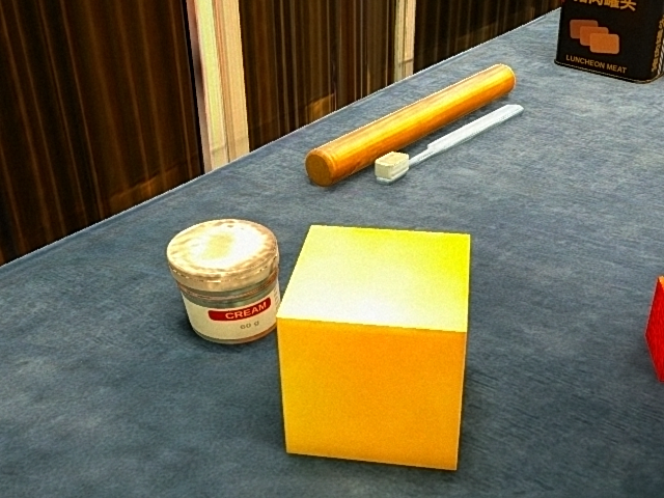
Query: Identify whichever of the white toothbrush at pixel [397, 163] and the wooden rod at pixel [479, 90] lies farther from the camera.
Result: wooden rod
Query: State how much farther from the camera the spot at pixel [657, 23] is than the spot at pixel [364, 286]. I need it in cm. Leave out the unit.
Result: 36.5
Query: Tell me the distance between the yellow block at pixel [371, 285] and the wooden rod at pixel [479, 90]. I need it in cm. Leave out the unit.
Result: 37.3
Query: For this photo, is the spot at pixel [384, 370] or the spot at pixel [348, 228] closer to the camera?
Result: spot at pixel [384, 370]
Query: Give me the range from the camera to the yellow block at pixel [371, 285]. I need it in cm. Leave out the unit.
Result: 30.2
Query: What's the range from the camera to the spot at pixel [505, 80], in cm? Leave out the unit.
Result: 65.6
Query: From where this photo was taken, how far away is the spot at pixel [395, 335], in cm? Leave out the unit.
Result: 28.2
